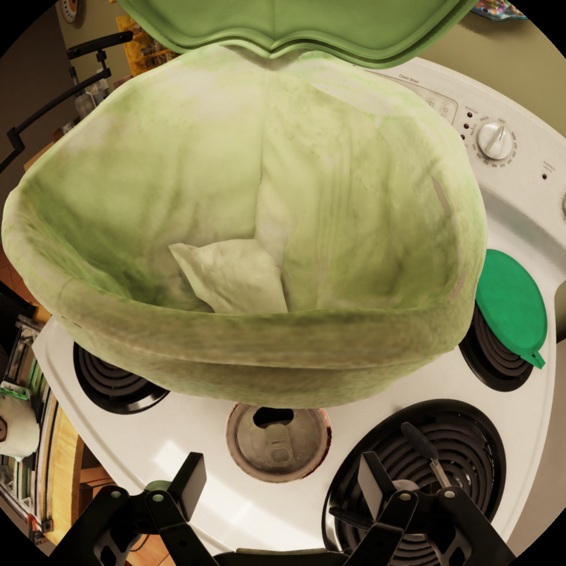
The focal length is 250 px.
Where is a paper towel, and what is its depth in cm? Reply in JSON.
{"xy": [216, 273], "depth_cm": 25.9}
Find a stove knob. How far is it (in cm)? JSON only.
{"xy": [494, 146], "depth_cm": 19.2}
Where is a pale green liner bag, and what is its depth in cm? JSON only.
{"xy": [254, 163], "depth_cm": 22.1}
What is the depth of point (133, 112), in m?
0.148
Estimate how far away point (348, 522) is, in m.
0.135
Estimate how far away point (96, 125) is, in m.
0.129
